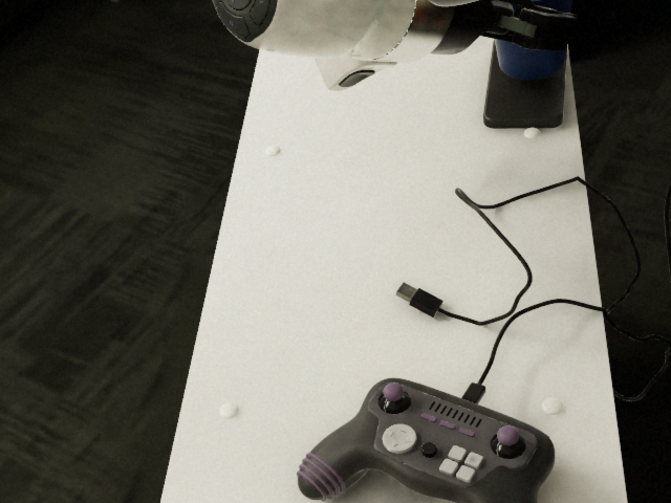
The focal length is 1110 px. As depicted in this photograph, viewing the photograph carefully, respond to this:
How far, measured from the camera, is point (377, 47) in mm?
783

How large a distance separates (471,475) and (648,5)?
165.9 cm

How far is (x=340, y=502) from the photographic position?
704mm

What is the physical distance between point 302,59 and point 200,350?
0.383 metres

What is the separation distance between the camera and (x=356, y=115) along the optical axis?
100.7cm

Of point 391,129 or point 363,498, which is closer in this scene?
point 363,498

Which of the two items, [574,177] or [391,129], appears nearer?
[574,177]

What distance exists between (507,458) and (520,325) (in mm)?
154

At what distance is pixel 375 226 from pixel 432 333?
12.8 centimetres

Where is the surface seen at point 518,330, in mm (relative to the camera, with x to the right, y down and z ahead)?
(130, 56, 792)

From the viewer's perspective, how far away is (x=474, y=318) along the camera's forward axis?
80.7cm

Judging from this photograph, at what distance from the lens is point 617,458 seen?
70.3cm

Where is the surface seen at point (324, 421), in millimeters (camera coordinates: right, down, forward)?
(-8, 116, 754)

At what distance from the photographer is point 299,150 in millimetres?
981

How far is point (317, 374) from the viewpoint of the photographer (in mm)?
786

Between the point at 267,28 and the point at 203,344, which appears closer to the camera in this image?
the point at 267,28

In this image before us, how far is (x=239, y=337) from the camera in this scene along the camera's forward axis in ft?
2.698

